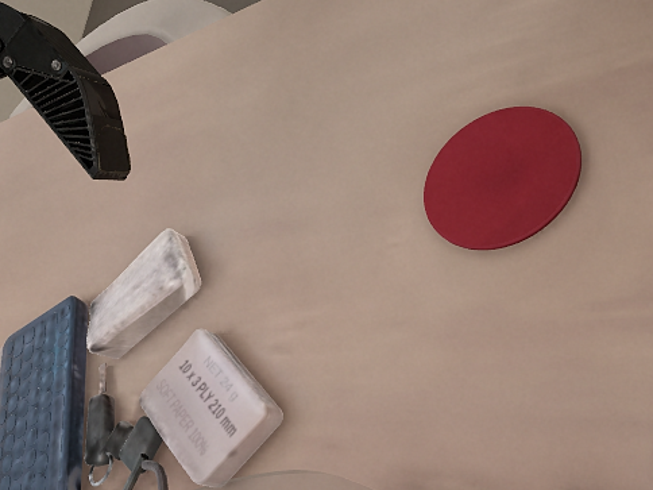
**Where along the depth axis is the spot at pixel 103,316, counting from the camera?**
0.538 metres.

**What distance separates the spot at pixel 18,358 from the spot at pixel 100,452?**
0.177 metres.

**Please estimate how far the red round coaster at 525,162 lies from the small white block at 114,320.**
0.323 metres.

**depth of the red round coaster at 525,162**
0.399 metres.

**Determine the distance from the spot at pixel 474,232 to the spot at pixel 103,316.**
0.307 metres.

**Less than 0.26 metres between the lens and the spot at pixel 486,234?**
No.

